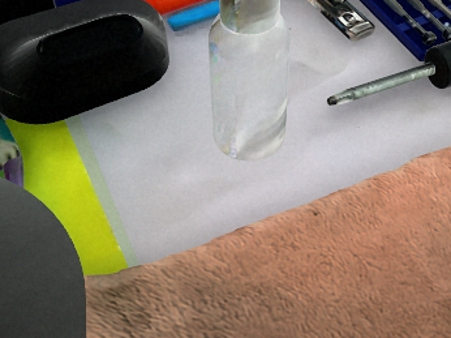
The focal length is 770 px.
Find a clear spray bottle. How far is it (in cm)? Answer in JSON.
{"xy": [243, 72], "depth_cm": 26.9}
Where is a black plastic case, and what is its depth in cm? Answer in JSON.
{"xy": [91, 71], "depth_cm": 28.4}
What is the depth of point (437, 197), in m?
0.292
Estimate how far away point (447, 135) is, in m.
0.321
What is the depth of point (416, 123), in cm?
32.4
